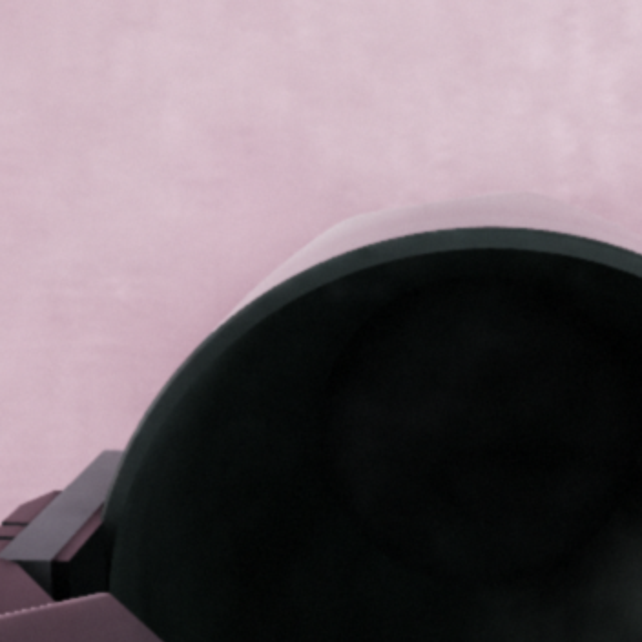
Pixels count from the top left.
Please report the distance between the lens and point (x=393, y=465).
201 mm or so.

Which is further off, point (x=593, y=225) or point (x=473, y=619)?
I'd go with point (x=473, y=619).

Can you tell how far point (x=528, y=349) is from the camera?
I'd estimate 196 mm.

How far is point (x=217, y=575) away from point (x=393, y=465)?
Somewhere around 35 mm.

What's the depth to point (x=469, y=285)?
Roughly 195 mm.

Tell me if point (x=347, y=588) is beyond 100 mm from the camera.
Yes.

